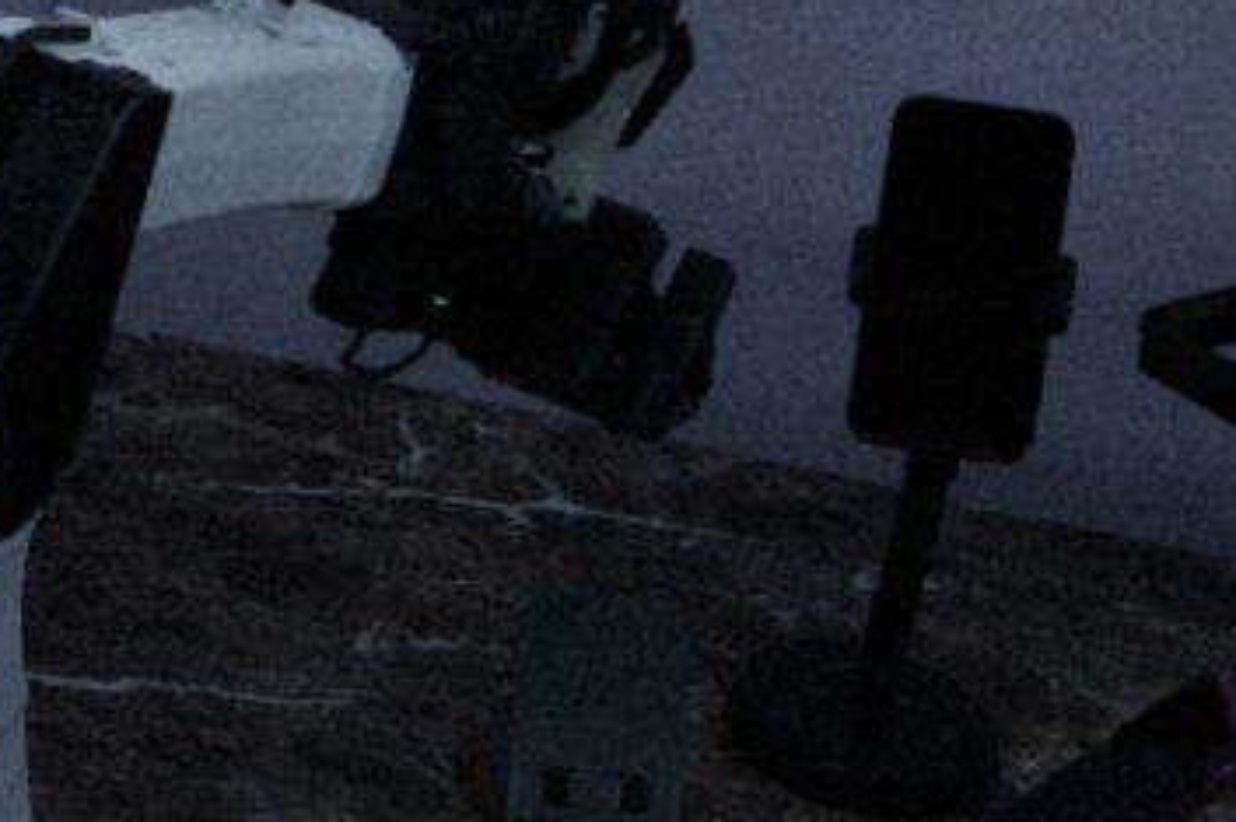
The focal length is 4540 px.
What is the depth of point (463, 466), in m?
2.009
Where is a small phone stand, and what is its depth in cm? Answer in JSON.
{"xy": [600, 669], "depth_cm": 174.6}
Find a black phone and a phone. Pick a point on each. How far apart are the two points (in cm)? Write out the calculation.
Black phone: at (985, 169), depth ≈ 177.8 cm
Phone: at (1125, 809), depth ≈ 165.2 cm
Offset in the image plane ≈ 23.0 cm
Depth offset = 177.8 − 165.2 = 12.6 cm
Total distance = √(offset in the image plane² + depth offset²) = √(23.0² + 12.6²) = 26.2 cm
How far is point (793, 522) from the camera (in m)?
2.017
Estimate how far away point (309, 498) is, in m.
1.956
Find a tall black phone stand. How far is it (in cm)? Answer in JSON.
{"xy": [894, 708], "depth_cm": 183.7}
